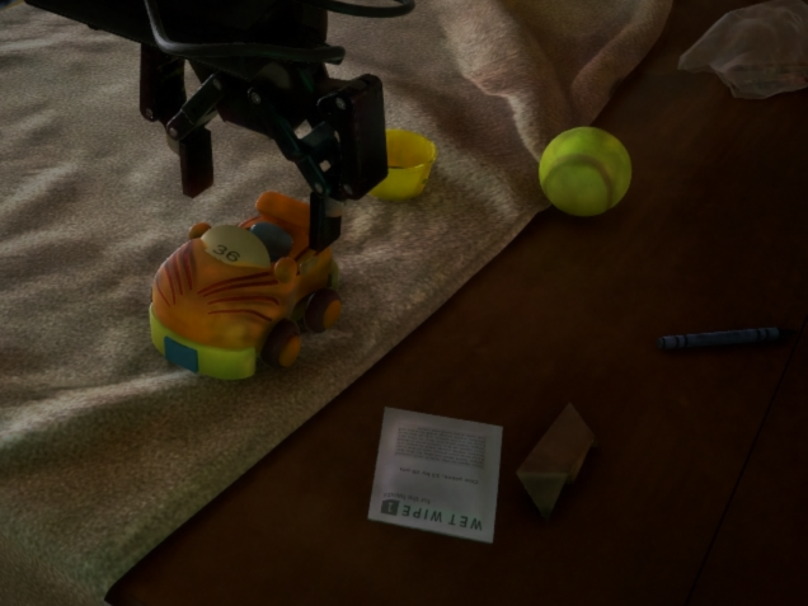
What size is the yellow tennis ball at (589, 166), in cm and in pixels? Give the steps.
Physical span ~ 6.3 cm
Endpoints: (552, 203), (617, 139)
Apparent span = sqrt((617 - 552)**2 + (203 - 139)**2) = 91 px
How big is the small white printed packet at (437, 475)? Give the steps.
Physical span ~ 6.4 cm
Endpoints: (376, 465), (497, 485)
Apparent span = sqrt((497 - 376)**2 + (485 - 465)**2) = 123 px
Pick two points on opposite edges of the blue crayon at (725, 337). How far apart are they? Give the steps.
Physical span ~ 9.1 cm
Endpoints: (657, 343), (797, 331)
Apparent span = sqrt((797 - 657)**2 + (343 - 331)**2) = 141 px
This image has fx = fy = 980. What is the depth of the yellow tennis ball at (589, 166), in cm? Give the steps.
Depth = focal length * physical span / apparent span = 980 * 6.3 / 91 = 67.8 cm
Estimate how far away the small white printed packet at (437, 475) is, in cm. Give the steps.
Depth = focal length * physical span / apparent span = 980 * 6.4 / 123 = 51.0 cm
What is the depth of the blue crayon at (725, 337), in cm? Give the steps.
Depth = focal length * physical span / apparent span = 980 * 9.1 / 141 = 63.2 cm
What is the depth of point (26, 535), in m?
0.467
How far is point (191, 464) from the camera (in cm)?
50.4
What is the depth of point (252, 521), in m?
0.487
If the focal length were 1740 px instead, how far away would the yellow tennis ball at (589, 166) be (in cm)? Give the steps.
Depth = focal length * physical span / apparent span = 1740 * 6.3 / 91 = 120.5 cm
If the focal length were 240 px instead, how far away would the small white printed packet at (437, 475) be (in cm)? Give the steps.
Depth = focal length * physical span / apparent span = 240 * 6.4 / 123 = 12.5 cm
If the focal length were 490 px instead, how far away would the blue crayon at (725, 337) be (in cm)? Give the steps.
Depth = focal length * physical span / apparent span = 490 * 9.1 / 141 = 31.6 cm
